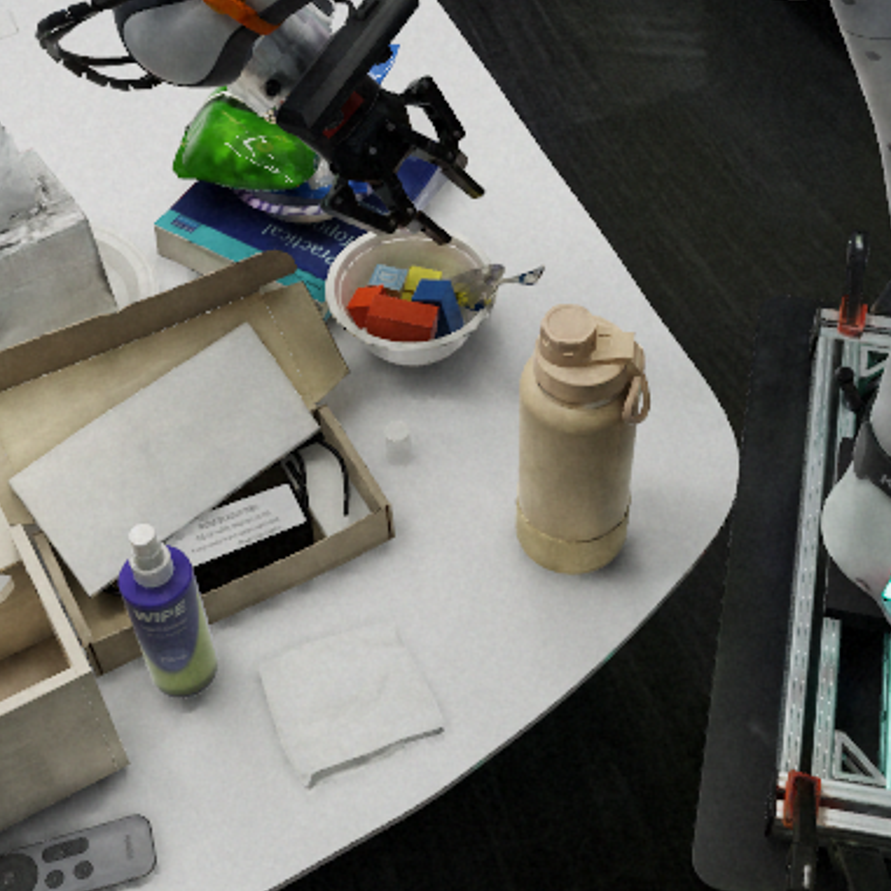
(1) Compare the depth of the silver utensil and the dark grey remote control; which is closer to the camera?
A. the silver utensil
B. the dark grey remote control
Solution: B
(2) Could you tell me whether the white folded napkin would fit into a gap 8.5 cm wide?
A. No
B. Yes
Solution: A
